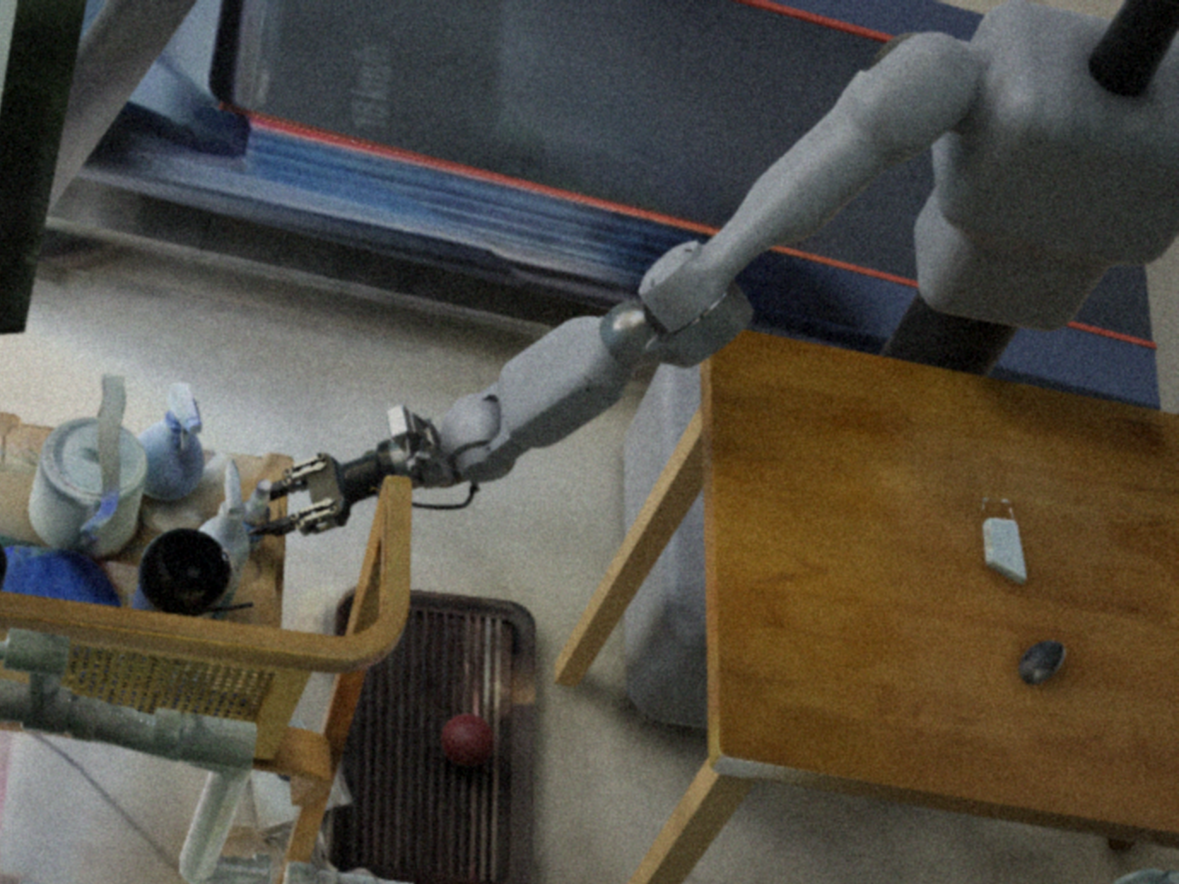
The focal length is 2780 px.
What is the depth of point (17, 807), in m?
3.523
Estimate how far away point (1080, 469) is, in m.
3.305
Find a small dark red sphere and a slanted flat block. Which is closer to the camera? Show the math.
Small dark red sphere: pixel (469, 749), depth ≈ 366.0 cm
Slanted flat block: pixel (1003, 546), depth ≈ 318.3 cm
Compare the depths: 318.3 < 366.0
Closer: slanted flat block
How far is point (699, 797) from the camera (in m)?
3.079
